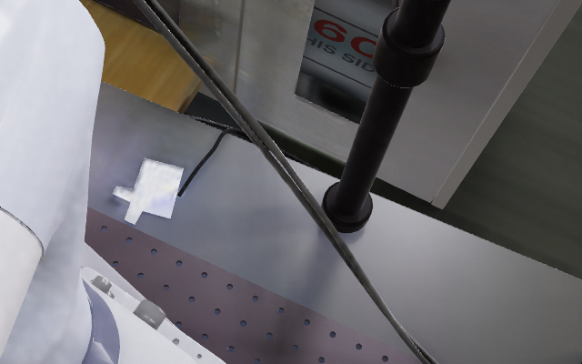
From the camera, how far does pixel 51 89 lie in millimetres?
382

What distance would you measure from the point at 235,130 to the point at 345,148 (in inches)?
32.90

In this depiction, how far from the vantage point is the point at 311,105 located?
1.609 m

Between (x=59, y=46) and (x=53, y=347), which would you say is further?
(x=53, y=347)

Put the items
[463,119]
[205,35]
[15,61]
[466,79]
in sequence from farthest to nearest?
[205,35], [463,119], [466,79], [15,61]

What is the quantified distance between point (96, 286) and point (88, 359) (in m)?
0.100

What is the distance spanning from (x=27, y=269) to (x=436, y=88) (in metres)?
1.090

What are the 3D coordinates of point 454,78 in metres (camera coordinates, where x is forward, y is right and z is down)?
(1.354, 0.251, -0.159)

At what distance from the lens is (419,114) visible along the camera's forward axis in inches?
58.13

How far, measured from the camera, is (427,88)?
140.7 centimetres

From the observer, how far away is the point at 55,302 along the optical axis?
47.4 centimetres

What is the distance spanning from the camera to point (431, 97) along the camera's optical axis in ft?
4.668

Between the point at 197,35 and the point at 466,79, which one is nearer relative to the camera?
the point at 466,79

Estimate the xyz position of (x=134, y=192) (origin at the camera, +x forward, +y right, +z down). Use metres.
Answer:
(0.825, -0.147, 0.010)

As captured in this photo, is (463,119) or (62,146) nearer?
(62,146)

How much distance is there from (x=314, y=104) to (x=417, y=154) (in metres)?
0.208

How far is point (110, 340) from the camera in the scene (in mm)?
587

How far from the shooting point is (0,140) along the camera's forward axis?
361 mm

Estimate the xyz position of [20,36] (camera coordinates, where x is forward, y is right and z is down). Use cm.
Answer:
(37.7, -11.6, -6.2)

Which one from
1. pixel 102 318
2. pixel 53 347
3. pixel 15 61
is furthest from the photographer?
pixel 102 318

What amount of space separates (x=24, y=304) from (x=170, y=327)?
0.250 meters

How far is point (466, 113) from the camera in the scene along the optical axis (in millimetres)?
1414

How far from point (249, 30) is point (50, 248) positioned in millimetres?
1090
